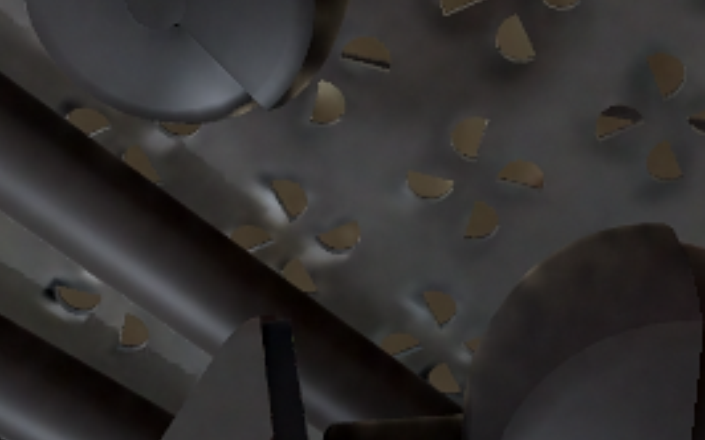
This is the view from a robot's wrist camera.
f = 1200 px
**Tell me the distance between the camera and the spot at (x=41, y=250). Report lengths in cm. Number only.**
17

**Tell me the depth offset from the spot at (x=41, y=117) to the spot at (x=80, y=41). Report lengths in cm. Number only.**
-2

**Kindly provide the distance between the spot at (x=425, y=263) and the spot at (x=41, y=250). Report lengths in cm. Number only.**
5

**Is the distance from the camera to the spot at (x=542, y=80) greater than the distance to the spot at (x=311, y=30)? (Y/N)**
Y.

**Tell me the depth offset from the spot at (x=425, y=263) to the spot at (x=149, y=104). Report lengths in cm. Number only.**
-3

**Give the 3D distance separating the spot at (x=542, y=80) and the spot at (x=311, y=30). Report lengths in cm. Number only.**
4

